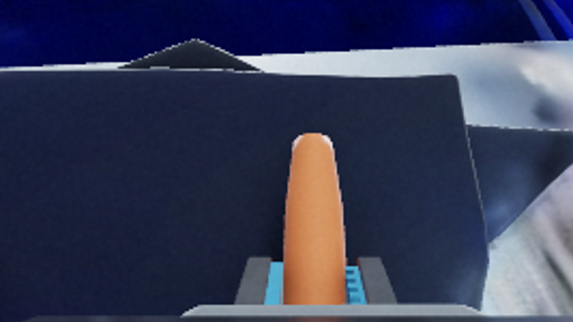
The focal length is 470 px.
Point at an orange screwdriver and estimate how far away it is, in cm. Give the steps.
Location: (310, 187)
Edge pixels: (285, 218), (343, 218)
Apparent size = 343 - 285 = 58 px
Actual size ≈ 1.6 cm
Distance from the camera = focal length · actual size / apparent size = 470 · 1.6 / 58 = 13.0 cm
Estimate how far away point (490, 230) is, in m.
0.179
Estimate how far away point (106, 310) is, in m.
0.138
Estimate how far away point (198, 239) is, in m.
0.154
